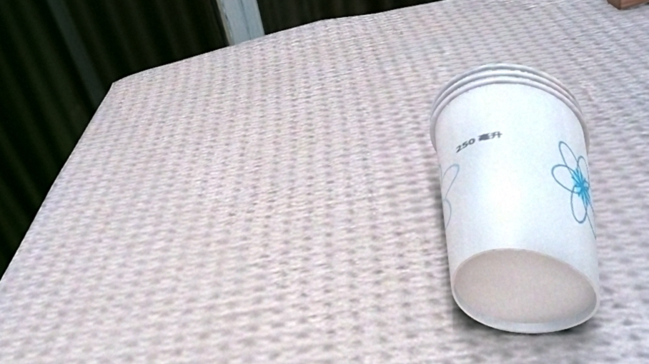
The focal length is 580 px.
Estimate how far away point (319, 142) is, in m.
0.365
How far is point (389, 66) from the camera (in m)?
0.427
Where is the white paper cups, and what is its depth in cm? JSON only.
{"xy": [540, 284], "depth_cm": 20.4}
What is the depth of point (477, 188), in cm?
21.4
